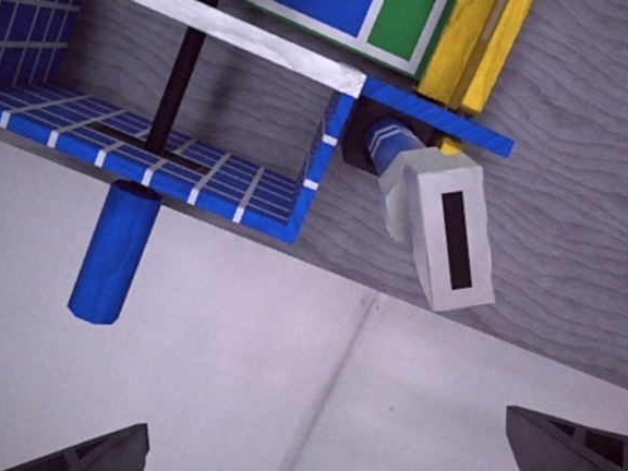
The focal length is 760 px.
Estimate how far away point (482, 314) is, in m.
0.272
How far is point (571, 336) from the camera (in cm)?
27.6
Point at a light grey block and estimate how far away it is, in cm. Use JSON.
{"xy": [430, 221], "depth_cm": 10.5}
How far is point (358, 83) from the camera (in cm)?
18.5
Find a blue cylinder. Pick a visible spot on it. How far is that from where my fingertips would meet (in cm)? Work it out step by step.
Where the fingertips would meet: at (329, 427), depth ≈ 11.5 cm
Blue cylinder: at (117, 225), depth ≈ 21.1 cm
Forward = object depth - fingertip depth = 21.1 - 11.5 = 9.6 cm
Right of the fingertips ≈ -6.2 cm
Down from the fingertips ≈ -3.2 cm
Straight-line distance = sqrt(forward^2 + right^2 + down^2) = sqrt(9.6^2 + (-6.2)^2 + (-3.2)^2) = 11.9 cm
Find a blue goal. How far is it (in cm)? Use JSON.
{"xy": [5, 41], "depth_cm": 19.7}
